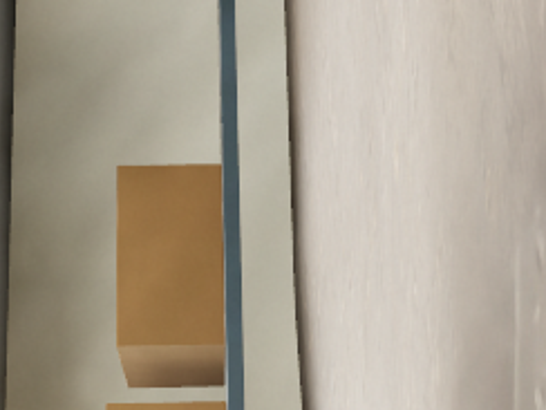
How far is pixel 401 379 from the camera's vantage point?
5.606 feet

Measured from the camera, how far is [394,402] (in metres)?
1.775

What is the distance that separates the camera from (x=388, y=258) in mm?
1822

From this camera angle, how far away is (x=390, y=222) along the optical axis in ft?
5.885

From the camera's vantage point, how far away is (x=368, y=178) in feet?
6.627

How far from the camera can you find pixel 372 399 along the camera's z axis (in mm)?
2025

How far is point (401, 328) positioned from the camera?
5.585 ft

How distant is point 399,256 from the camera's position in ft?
5.621
